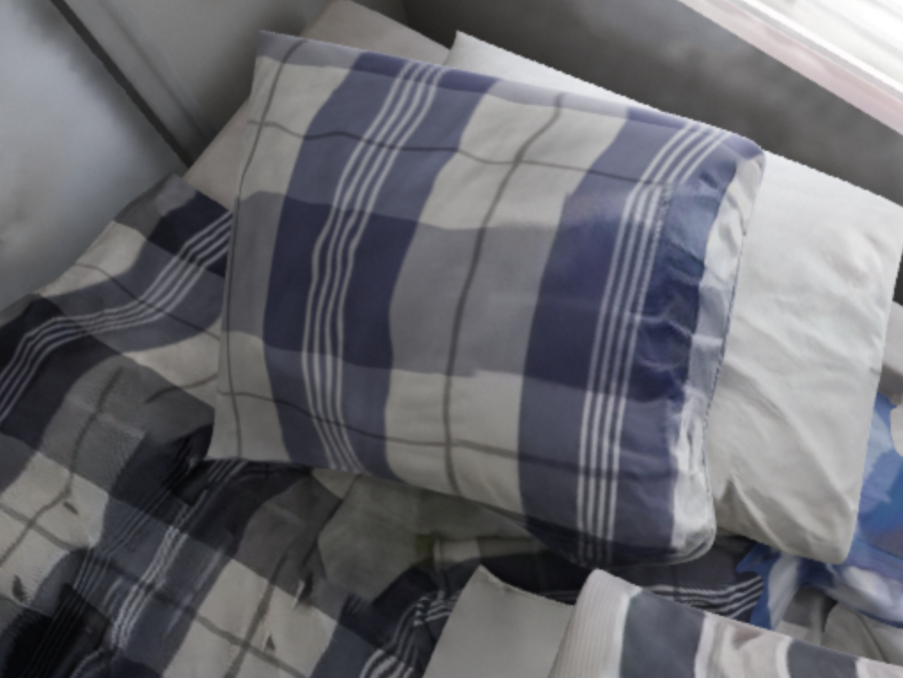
The real width of the blue plaid pillow at (380, 258) is roughly 21.4 inches.
